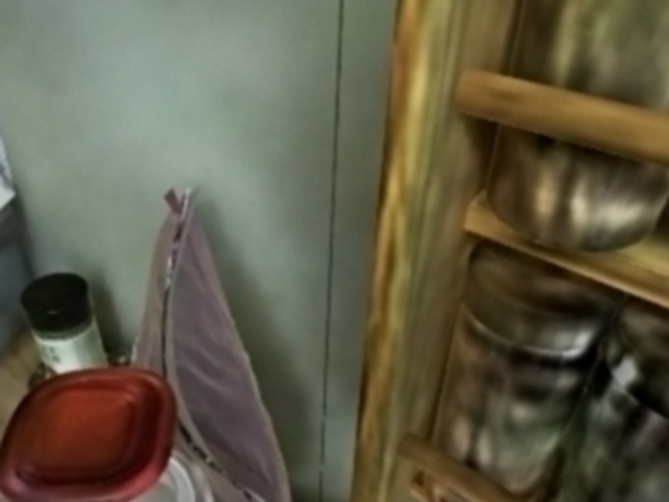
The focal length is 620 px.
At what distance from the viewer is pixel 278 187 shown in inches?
12.96

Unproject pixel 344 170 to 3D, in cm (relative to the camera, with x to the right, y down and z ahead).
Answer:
(0.3, -3.7, 29.7)

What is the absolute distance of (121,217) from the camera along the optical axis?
44.3 centimetres

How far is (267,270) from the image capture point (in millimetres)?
367

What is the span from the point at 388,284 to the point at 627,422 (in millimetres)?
70

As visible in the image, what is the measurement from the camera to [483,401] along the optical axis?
0.612ft

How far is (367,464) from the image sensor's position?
209 mm

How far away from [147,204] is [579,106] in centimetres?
33.9

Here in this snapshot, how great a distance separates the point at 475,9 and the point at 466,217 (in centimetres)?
5.9

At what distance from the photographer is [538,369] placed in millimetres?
173

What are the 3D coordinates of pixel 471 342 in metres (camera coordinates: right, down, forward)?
(0.039, 0.028, 0.183)

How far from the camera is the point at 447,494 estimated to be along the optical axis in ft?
0.717

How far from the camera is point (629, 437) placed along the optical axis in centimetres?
16.1

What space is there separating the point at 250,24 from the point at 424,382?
0.184 meters

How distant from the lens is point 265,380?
0.427 metres

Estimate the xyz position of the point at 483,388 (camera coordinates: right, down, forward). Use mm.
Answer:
(43, 42, 184)
